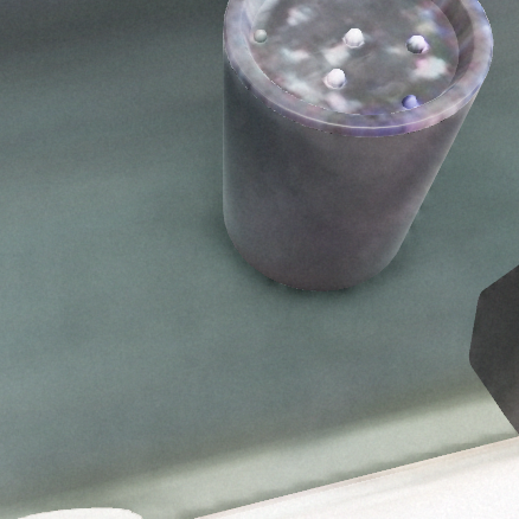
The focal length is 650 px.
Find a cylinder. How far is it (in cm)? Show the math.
Location: (373, 89)
Edge pixels: (223, 120), (463, 120)
Span in pixels = 463 - 223 = 240 px
Physical span ≈ 6.6 cm
Distance = focal length · physical span / span in pixels = 650 · 6.6 / 240 = 17.9 cm
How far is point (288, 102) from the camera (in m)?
0.16
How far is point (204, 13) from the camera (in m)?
0.32
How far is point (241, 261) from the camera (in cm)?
25.2
